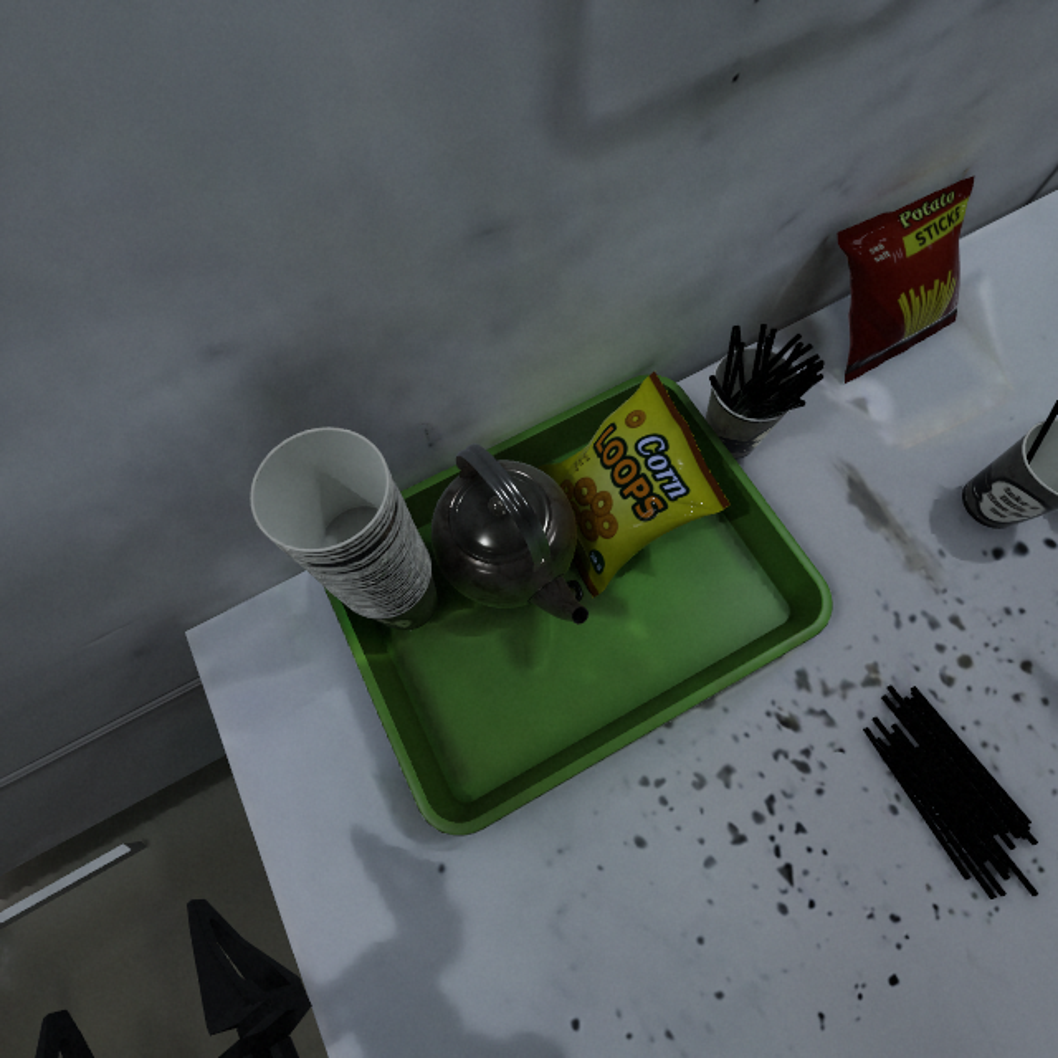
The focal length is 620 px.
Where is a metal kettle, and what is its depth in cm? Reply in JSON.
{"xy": [543, 571], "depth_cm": 48.2}
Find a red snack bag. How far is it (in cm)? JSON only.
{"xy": [916, 303], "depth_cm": 57.0}
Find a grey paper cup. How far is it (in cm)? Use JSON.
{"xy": [719, 417], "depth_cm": 53.7}
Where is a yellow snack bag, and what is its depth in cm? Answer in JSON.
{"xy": [647, 458], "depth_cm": 50.0}
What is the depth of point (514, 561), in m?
0.474
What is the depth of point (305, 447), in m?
0.349
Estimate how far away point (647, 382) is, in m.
0.521
